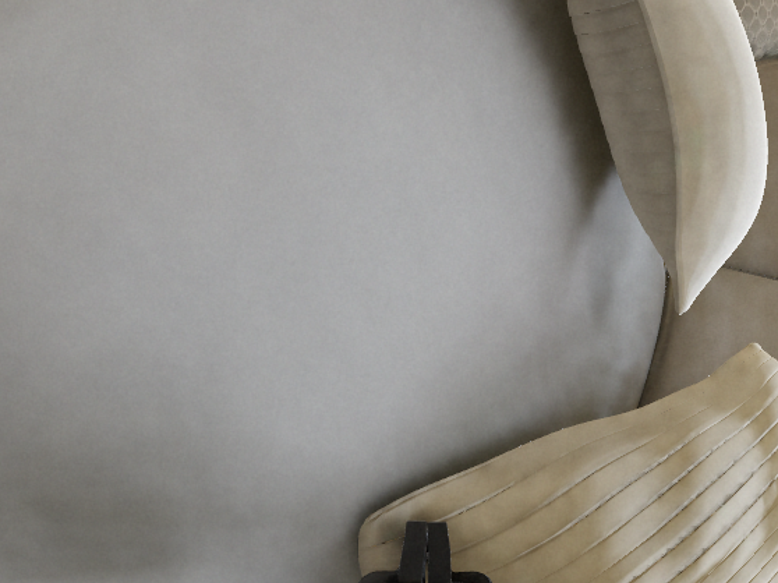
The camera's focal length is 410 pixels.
**Question:** Pixel (654, 384): nearer than 70 centimeters to the end effector's fingertips? Write 1 for yes and 0 for no.
**Answer:** 1

**Question:** Give the sideways, vertical and forward/back distances from the fingertips to pixel (607, 428).
**Answer:** Right 9.3 centimeters; up 1.7 centimeters; forward 6.2 centimeters

**Question:** Pixel (616, 516) sideways from the fingers: how far?
**Answer:** Right 8.0 centimeters

**Question:** Is pixel (616, 516) beyond where the jaws end up after a 2.6 centimeters advance along their pointing direction? Write 1 for yes and 0 for no.
**Answer:** 0

